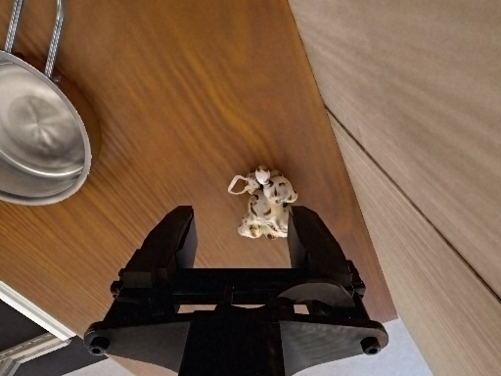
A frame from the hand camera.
Forward gap along the gripper's axis between gripper tips and the silver metal pot seen at (42, 138)?
A: 33mm
B: 66mm
C: 267mm
D: 132mm
B
Robot: what's my move to the surface at (66, 22) in my own frame, on all axes?
A: 108mm to the right; 101mm down; 68mm forward
B: 108mm to the left; 101mm down; 68mm forward
C: 108mm to the left; 101mm up; 68mm forward
D: 108mm to the right; 101mm up; 68mm forward
C
From the tips of the fingers, how far forward along the approach axis is the spotted white toy seen at (267, 200)?
A: 71mm
B: 41mm
B
How far do I need to slide sideways to line up with the silver metal pot seen at (42, 138)?
A: 147mm to the left
B: 147mm to the right
A
How far forward of the tool tip is the surface at (5, 218), along the tool axis?
A: 38mm
B: 195mm
C: 66mm
D: 113mm
C
What is the lateral distance, with direction, from the gripper tips to the spotted white toy seen at (267, 200) in millimeters?
16mm to the right
